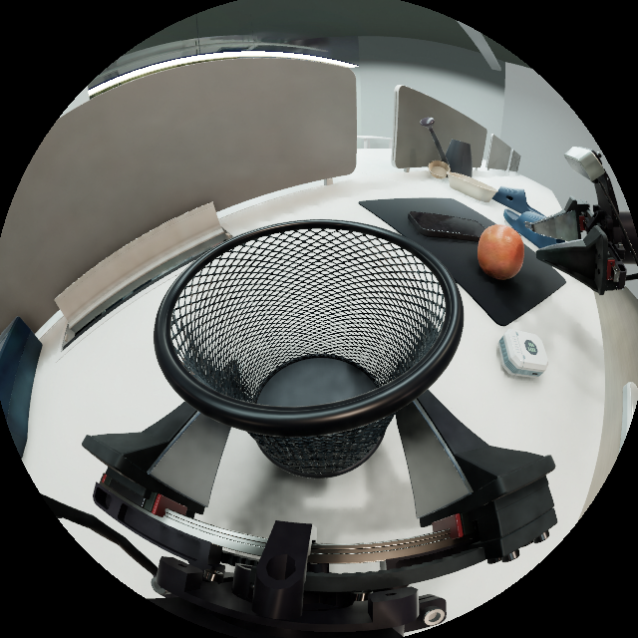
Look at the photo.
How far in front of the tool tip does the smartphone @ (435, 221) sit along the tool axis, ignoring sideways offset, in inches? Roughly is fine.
Along the tool axis, the smartphone @ (435, 221) sits beyond the tool tip by 12 in.
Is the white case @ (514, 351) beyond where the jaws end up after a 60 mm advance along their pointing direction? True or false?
false
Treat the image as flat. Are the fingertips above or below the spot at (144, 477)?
The fingertips appear above the spot at (144, 477) in the image.
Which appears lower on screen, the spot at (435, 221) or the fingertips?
The fingertips are lower in the camera image.
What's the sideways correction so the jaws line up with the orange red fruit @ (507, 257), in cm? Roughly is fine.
The lateral move that lines the hand up with the orange red fruit @ (507, 257) is 22 cm to the right.
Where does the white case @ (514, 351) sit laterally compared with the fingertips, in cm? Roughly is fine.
Measured sideways from the fingers, the position of the white case @ (514, 351) is 17 cm to the right.
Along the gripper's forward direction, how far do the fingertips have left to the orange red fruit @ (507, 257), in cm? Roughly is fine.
For the fingertips to be even with the orange red fruit @ (507, 257), the arm must advance 14 cm.
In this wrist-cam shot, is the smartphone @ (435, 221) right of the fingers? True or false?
true
